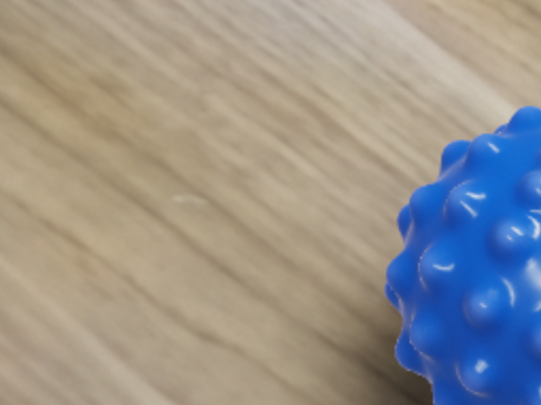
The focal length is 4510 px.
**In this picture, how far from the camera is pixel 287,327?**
~31.3 inches

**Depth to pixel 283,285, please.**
~31.6 inches

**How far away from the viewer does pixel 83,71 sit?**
~32.7 inches

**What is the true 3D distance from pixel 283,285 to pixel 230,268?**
~0.4 inches

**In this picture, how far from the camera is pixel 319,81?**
~33.1 inches

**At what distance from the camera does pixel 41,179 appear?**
~31.8 inches

